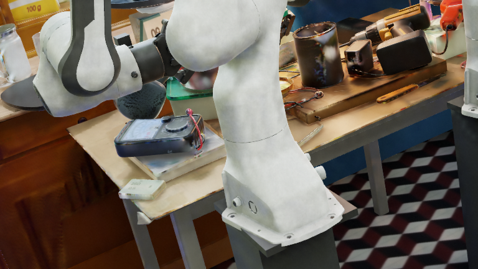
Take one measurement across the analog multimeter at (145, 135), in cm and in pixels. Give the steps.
Physical size ≈ 18.2 cm
Edges: (114, 139), (204, 128)
Apparent size = √((204 - 114)² + (139 - 128)²) = 91 px
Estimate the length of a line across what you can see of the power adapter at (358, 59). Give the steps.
Physical size ≈ 8.3 cm
Edges: (356, 40), (361, 75)
Apparent size = √((361 - 356)² + (75 - 40)²) = 35 px
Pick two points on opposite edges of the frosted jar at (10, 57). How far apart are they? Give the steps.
Physical size ≈ 12.4 cm
Edges: (3, 36), (18, 80)
Apparent size = √((18 - 3)² + (80 - 36)²) = 46 px
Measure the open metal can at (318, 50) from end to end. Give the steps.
Physical size ≈ 15.2 cm
Edges: (313, 23), (325, 88)
Apparent size = √((325 - 313)² + (88 - 23)²) = 66 px
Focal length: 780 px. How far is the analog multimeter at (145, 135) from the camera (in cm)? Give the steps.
Depth = focal length · physical size / apparent size = 780 · 18.2 / 91 = 156.0 cm
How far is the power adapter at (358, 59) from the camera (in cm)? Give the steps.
Depth = focal length · physical size / apparent size = 780 · 8.3 / 35 = 185.0 cm
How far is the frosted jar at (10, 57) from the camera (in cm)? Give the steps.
Depth = focal length · physical size / apparent size = 780 · 12.4 / 46 = 210.3 cm
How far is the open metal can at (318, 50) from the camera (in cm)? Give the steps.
Depth = focal length · physical size / apparent size = 780 · 15.2 / 66 = 179.6 cm
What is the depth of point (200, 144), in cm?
156.4
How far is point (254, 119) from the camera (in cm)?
122.5
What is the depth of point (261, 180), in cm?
123.2
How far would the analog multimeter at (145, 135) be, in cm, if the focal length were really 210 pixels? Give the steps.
Depth = focal length · physical size / apparent size = 210 · 18.2 / 91 = 42.0 cm
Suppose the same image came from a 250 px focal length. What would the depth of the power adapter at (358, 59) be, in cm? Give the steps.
Depth = focal length · physical size / apparent size = 250 · 8.3 / 35 = 59.3 cm
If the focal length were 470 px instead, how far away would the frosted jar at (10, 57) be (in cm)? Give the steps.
Depth = focal length · physical size / apparent size = 470 · 12.4 / 46 = 126.7 cm
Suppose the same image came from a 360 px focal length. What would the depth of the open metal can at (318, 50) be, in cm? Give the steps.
Depth = focal length · physical size / apparent size = 360 · 15.2 / 66 = 82.9 cm
